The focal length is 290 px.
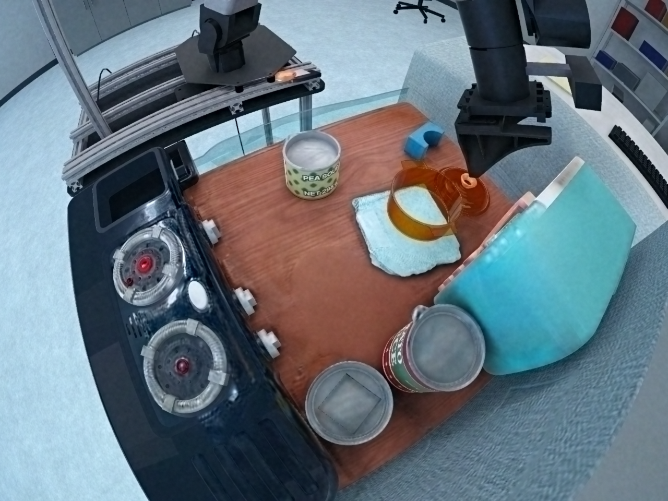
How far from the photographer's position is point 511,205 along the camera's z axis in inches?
14.84

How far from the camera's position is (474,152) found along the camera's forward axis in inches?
11.44

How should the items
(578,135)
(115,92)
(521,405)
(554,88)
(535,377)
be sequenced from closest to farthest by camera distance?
(521,405) < (535,377) < (578,135) < (115,92) < (554,88)

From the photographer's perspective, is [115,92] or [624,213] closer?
[624,213]

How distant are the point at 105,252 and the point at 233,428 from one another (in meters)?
0.23

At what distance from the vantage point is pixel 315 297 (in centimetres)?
30.1

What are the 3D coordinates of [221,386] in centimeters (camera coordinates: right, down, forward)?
(-9.3, 11.2, 21.1)

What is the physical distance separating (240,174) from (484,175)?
356 millimetres

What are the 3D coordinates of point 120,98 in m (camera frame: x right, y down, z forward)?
(-0.464, -0.330, 0.461)

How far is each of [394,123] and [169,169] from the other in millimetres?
343

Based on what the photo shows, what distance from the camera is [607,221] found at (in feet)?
0.59

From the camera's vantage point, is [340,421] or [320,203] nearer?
[340,421]

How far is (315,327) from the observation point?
0.29 metres

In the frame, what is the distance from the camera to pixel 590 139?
326mm

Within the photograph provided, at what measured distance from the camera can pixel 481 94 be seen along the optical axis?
24.0 centimetres

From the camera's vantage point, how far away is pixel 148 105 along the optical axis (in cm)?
44.2

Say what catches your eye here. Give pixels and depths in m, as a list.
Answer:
- pineapple can (383, 415): 0.206 m
- teal toy microwave (524, 269): 0.165 m
- orange pot (451, 209): 0.344 m
- light blue towel (416, 253): 0.321 m
- tomato sauce can (393, 368): 0.234 m
- dark blue toy stove (200, 378): 0.216 m

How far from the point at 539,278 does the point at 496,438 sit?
0.384 ft
